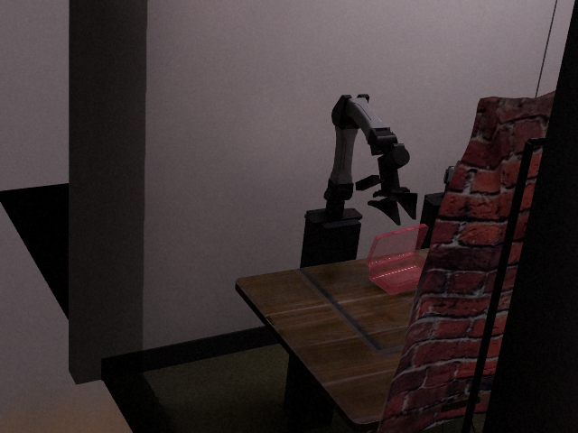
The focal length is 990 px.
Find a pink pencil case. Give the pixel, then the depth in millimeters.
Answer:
[390, 270], 3100 millimeters

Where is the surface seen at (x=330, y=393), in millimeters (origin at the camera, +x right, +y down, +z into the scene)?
(104, 449, 2504)

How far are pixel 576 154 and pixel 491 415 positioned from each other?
1.856 feet

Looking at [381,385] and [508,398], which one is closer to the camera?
[508,398]

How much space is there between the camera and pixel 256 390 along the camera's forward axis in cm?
393.6

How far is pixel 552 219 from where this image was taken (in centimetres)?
165.2

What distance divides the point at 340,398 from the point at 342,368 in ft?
0.43

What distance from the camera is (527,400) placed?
70.15 inches

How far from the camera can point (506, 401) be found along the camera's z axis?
6.016 ft

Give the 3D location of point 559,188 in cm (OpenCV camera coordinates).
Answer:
(44.5, -4.5, 162.6)

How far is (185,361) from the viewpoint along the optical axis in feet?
13.27

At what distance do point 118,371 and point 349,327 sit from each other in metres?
1.42

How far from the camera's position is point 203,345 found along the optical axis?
4055 millimetres

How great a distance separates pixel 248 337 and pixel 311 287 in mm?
1238

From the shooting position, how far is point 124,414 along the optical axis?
371.7cm

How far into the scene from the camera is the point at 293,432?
2777 millimetres

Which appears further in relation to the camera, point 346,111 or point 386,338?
point 346,111

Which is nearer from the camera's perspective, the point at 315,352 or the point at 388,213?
the point at 315,352
